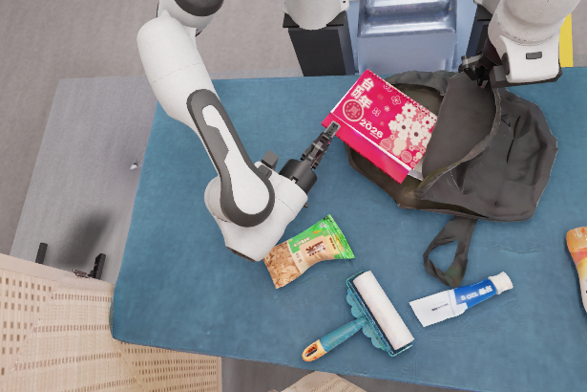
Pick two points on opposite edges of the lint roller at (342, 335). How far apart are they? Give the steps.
Actual size ≈ 21.7 cm
Edge pixels: (305, 360), (392, 304)
Apparent size = √((392 − 305)² + (360 − 304)²) = 103 px
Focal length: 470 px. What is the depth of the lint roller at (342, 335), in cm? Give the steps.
Distance = focal length × actual size ÷ apparent size = 470 × 21.7 ÷ 103 = 99.0 cm
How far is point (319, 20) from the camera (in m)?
1.260
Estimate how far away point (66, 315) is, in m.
1.006
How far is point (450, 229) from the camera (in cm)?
100.4
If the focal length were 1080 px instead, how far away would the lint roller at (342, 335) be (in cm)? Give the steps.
Distance = focal length × actual size ÷ apparent size = 1080 × 21.7 ÷ 103 = 227.5 cm
